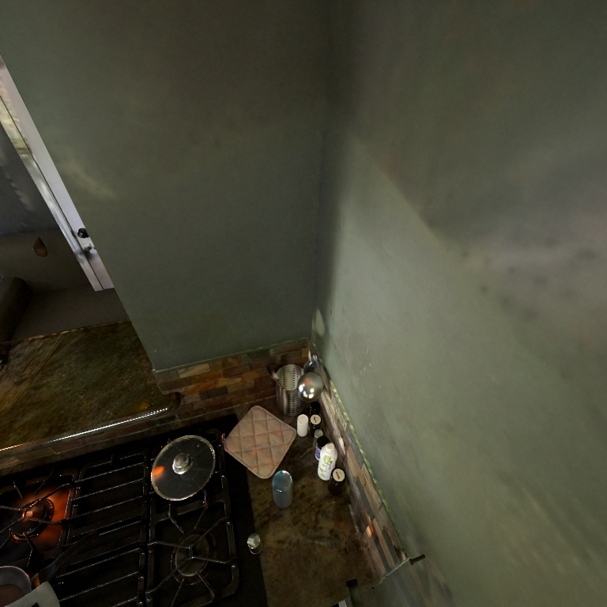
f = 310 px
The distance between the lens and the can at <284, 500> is 90.7 centimetres.
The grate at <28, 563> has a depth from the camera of 80.3 centimetres.
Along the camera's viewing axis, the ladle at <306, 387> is 93.8 centimetres out.
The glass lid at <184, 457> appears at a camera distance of 95.3 centimetres.
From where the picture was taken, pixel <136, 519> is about 92.4 centimetres away.
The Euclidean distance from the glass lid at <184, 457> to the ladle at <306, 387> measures 43.3 centimetres.
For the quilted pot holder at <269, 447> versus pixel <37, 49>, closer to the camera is pixel <37, 49>.
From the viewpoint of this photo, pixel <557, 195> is 25.1 centimetres away.
